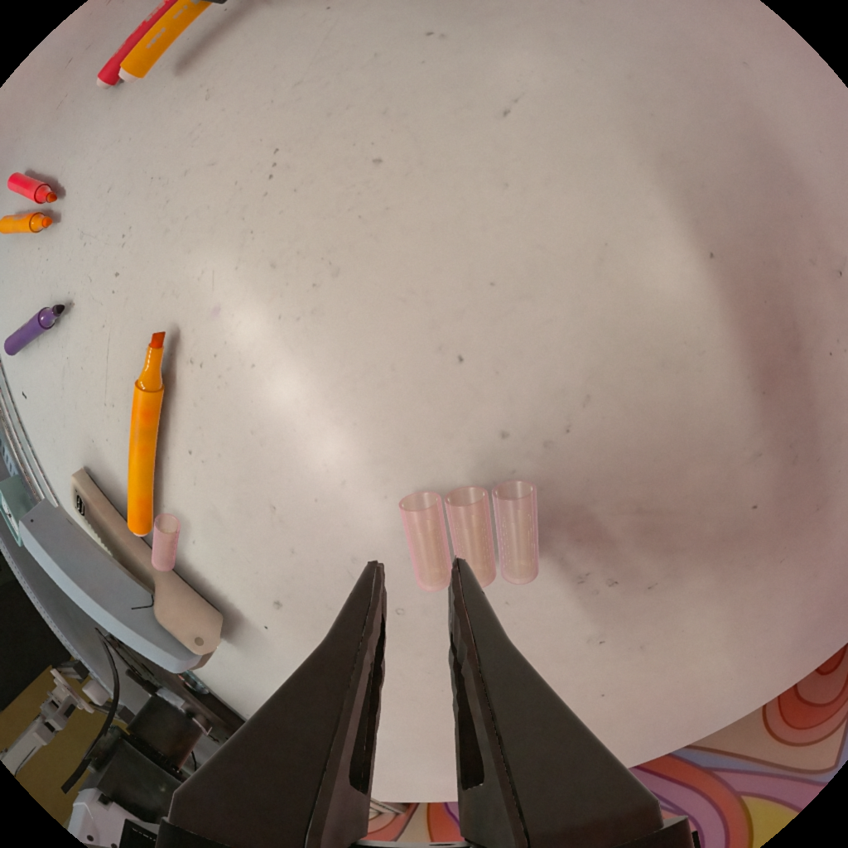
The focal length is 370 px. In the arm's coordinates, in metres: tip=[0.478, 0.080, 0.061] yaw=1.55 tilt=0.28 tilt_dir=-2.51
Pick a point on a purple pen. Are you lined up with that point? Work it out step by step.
Purple pen: pixel (37, 329)
Where the gripper would land: (430, 523)
Error right in the image ≈ -0.258 m
Error up in the image ≈ 0.080 m
Image right, in the arm's axes = (cos(yaw), sin(yaw)) = (cos(1.55), sin(1.55)) = (0.021, 1.000)
Image up, in the arm's axes = (-sin(yaw), cos(yaw)) = (-1.000, 0.021)
Move = error right × image right + error up × image up = -0.258 × (0.021, 1.000) + 0.080 × (-1.000, 0.021) = (-0.085, -0.256) m
Target = tip + move = (0.478, 0.080) + (-0.085, -0.256) = (0.393, -0.176) m
Distance to move = √((-0.085)² + (-0.256)²) = 0.270 m
Lined up (within 0.02 m)? 0.270 ≥ 0.02, so no
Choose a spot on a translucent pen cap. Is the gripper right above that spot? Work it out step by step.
Translucent pen cap: pixel (166, 553)
Where the gripper would land: (430, 523)
Error right in the image ≈ -0.147 m
Error up in the image ≈ -0.051 m
Image right, in the arm's axes = (cos(yaw), sin(yaw)) = (cos(1.55), sin(1.55)) = (0.021, 1.000)
Image up, in the arm's axes = (-sin(yaw), cos(yaw)) = (-1.000, 0.021)
Move = error right × image right + error up × image up = -0.147 × (0.021, 1.000) + (-0.051) × (-1.000, 0.021) = (0.048, -0.148) m
Target = tip + move = (0.478, 0.080) + (0.048, -0.148) = (0.526, -0.068) m
Distance to move = √(0.048² + (-0.148)²) = 0.156 m
Lined up (within 0.02 m)? 0.156 ≥ 0.02, so no
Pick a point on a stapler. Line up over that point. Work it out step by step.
Stapler: pixel (153, 609)
Where the gripper would land: (430, 523)
Error right in the image ≈ -0.155 m
Error up in the image ≈ -0.082 m
Image right, in the arm's axes = (cos(yaw), sin(yaw)) = (cos(1.55), sin(1.55)) = (0.021, 1.000)
Image up, in the arm's axes = (-sin(yaw), cos(yaw)) = (-1.000, 0.021)
Move = error right × image right + error up × image up = -0.155 × (0.021, 1.000) + (-0.082) × (-1.000, 0.021) = (0.079, -0.157) m
Target = tip + move = (0.478, 0.080) + (0.079, -0.157) = (0.557, -0.077) m
Distance to move = √(0.079² + (-0.157)²) = 0.176 m
Already lined up (within 0.02 m)? 0.176 ≥ 0.02, so no
